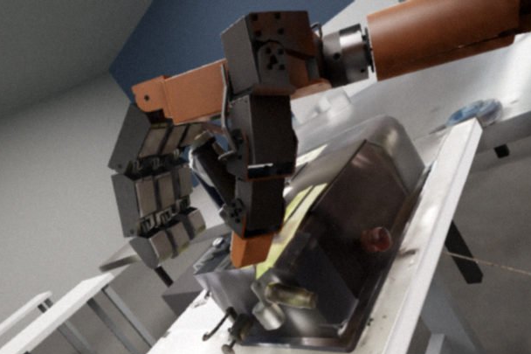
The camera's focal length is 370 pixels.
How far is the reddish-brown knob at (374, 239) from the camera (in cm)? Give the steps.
Real size: about 5.2 cm
Edges: (353, 241), (391, 238)
Size in the image = sqrt((391 - 353)^2 + (241 - 238)^2) = 38 px
Depth = focal length * real size / size in the image = 370 * 5.2 / 38 = 50.6 cm
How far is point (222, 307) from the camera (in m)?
0.583
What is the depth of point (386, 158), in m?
0.650
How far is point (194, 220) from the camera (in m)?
0.424
